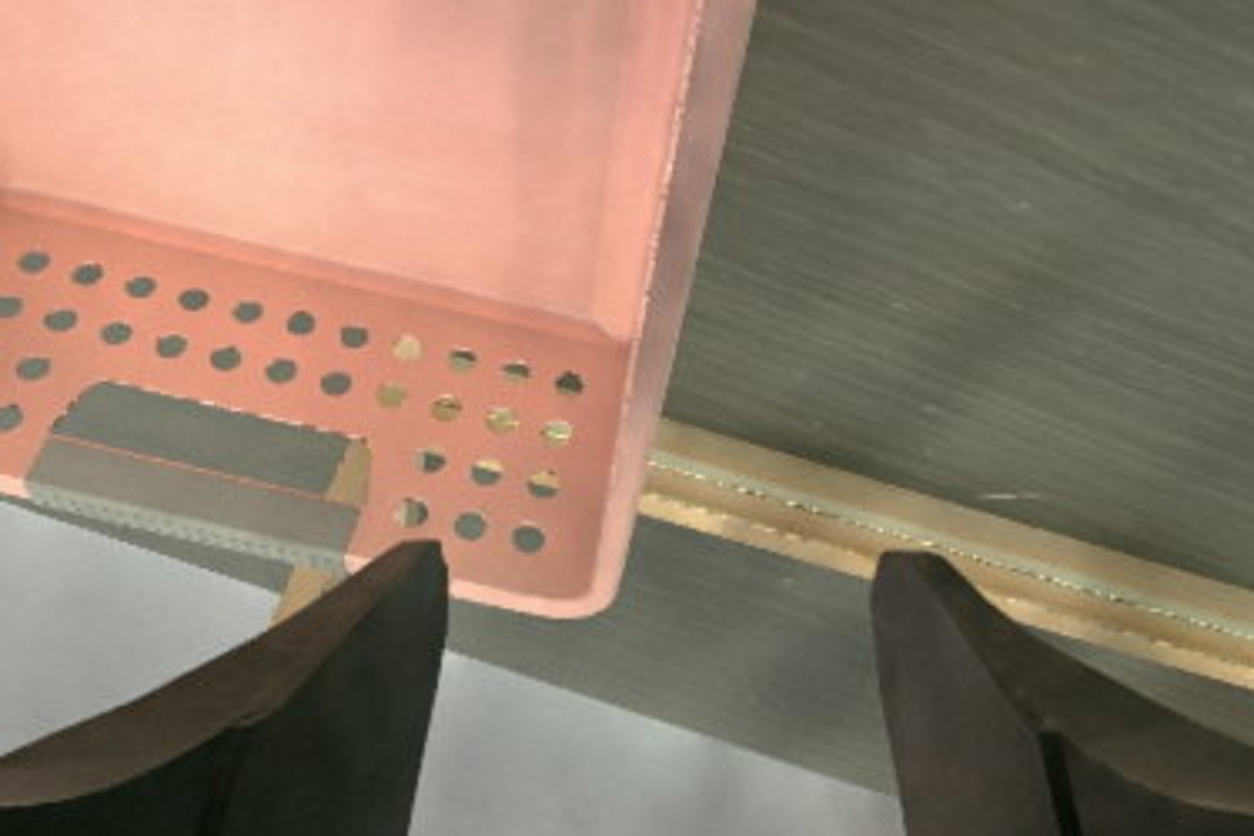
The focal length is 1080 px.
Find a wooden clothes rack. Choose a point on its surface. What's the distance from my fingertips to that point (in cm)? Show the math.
Where the fingertips would meet: pixel (659, 532), depth ≈ 14.5 cm
Wooden clothes rack: pixel (693, 486), depth ≈ 41.6 cm
Forward = object depth − fingertip depth = 41.6 − 14.5 = 27.1 cm
Right of the fingertips ≈ 1.8 cm
Down from the fingertips ≈ 0.4 cm
Total distance = √(forward² + right² + down²) = √(27.1² + 1.8² + 0.4²) = 27.2 cm
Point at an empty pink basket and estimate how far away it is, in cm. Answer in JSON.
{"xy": [65, 51], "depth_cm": 25.8}
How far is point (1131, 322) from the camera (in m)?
0.344
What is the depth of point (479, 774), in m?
0.675
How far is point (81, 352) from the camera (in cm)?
27.9
